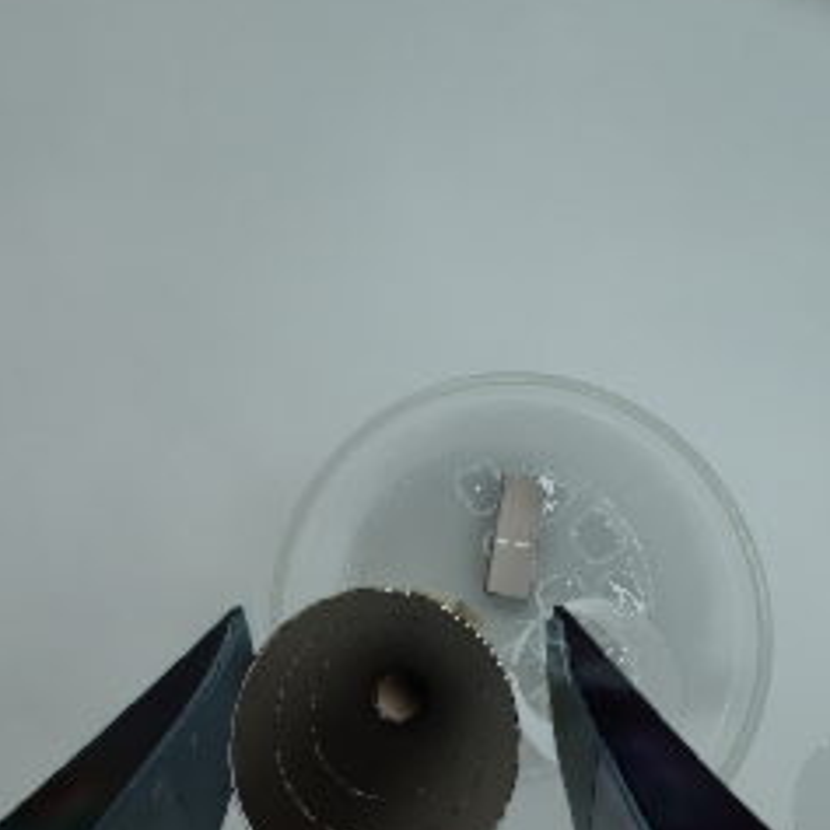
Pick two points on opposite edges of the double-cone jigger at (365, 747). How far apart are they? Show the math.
Physical span ≈ 4.4 cm
Opposite edges: (228, 747), (521, 747)
Span in the image = 521 - 228 = 293 px
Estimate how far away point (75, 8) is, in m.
0.338
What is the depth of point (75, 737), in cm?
25.4
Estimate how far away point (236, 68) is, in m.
0.328
